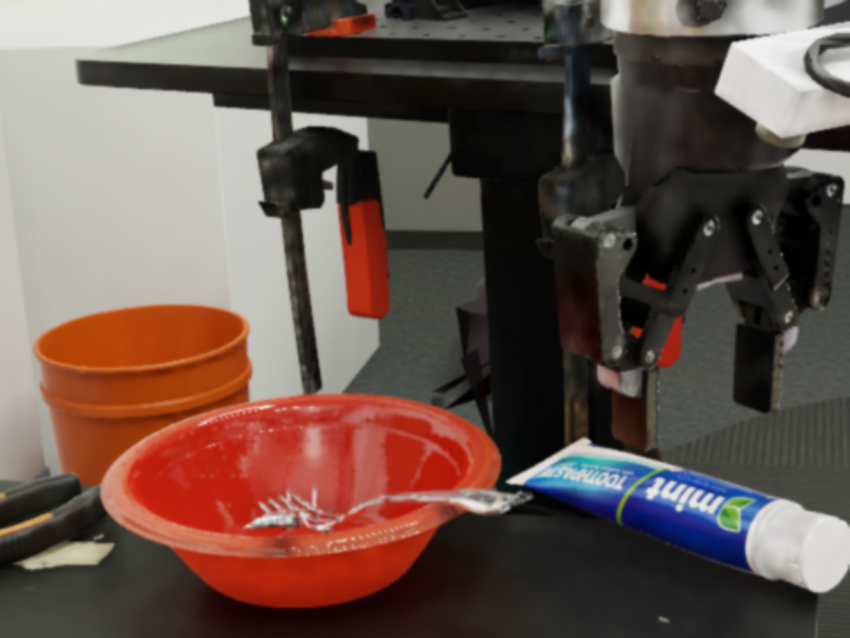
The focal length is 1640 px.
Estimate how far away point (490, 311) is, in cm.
100.8
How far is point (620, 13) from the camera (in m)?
0.645
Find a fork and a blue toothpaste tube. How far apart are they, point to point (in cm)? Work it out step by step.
Fork: at (497, 500), depth ~ 63.8 cm
Blue toothpaste tube: at (810, 538), depth ~ 66.1 cm
Offset across the image ~ 13.0 cm
Depth offset = 66.1 - 63.8 = 2.3 cm
Straight-line distance = sqrt(offset across the image**2 + depth offset**2) = sqrt(13.0**2 + 2.3**2) = 13.2 cm
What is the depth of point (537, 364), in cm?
99.6
